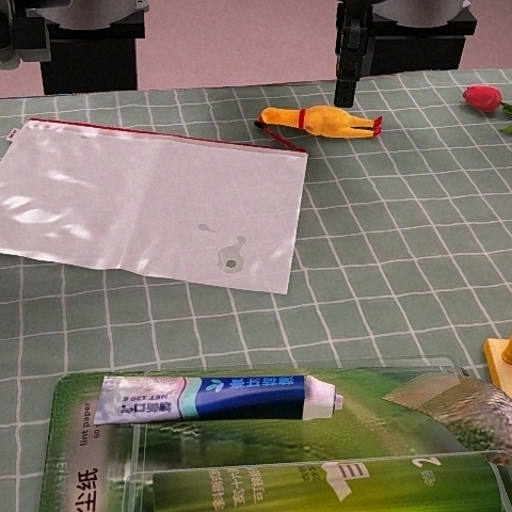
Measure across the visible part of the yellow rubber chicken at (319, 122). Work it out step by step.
True size ≈ 3.6 cm
Opposite edges: (318, 135), (322, 105)
Size in the image = √((322 − 318)² + (135 − 105)²) = 30 px
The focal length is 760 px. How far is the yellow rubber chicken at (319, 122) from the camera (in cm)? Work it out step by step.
Distance = focal length × true size ÷ size in the image = 760 × 3.6 ÷ 30 = 91.2 cm
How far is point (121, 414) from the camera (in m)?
0.554
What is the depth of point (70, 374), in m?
0.629
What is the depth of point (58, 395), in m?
0.613
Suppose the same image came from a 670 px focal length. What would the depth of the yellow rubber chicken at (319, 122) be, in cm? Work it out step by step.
Distance = focal length × true size ÷ size in the image = 670 × 3.6 ÷ 30 = 80.4 cm
